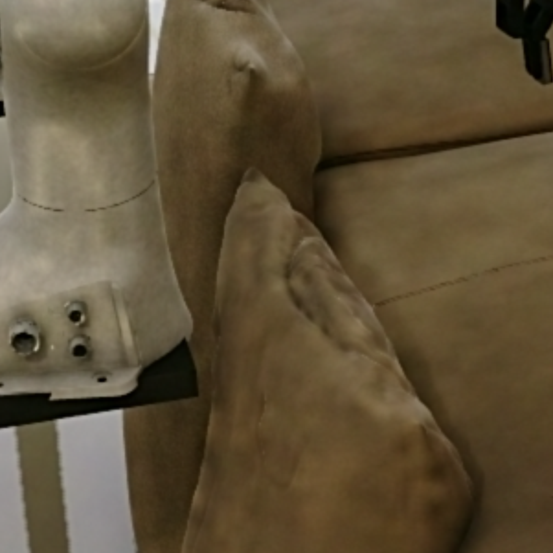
Operator: From the camera, how far is point [485, 182]? [feet] Number only.
Robot: 10.9
Operator: How far away does point [195, 37] sit from the point where this was shot? [feet] Number only.
Robot: 10.8
Operator: How far would I have to move to get from point [8, 70] to point [96, 346] in a straight line? [feet] Number only.
Robot: 0.8
Operator: What is the distance between the camera and point [33, 276]? [feet] Number only.
Robot: 9.6
Operator: Does the gap between the lens and point [96, 346] exceed 4 ft?
Robot: yes
